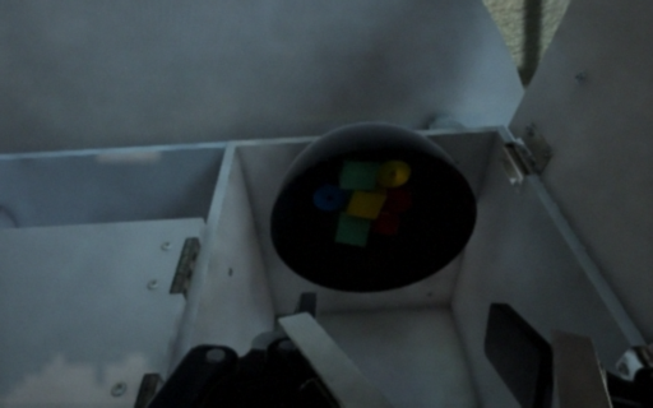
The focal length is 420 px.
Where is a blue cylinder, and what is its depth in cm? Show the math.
Position in the image: (332, 196)
Edges: (329, 173), (329, 210)
Size in pixels = 210 − 173 = 37 px
True size ≈ 3.6 cm
Depth = focal length × true size / size in pixels = 420 × 3.6 / 37 = 40.9 cm
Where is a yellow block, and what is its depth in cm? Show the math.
Position in the image: (371, 204)
Edges: (347, 197), (385, 201)
Size in pixels = √((385 − 347)² + (201 − 197)²) = 38 px
True size ≈ 3.5 cm
Depth = focal length × true size / size in pixels = 420 × 3.5 / 38 = 38.7 cm
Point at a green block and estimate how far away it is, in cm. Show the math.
Position in the image: (341, 228)
Edges: (331, 221), (368, 230)
Size in pixels = √((368 − 331)² + (230 − 221)²) = 38 px
True size ≈ 3.8 cm
Depth = focal length × true size / size in pixels = 420 × 3.8 / 38 = 42.0 cm
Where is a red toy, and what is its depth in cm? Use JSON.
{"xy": [390, 227], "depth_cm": 40.9}
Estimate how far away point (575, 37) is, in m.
0.303
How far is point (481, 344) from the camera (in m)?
0.452
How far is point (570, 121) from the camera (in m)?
0.301
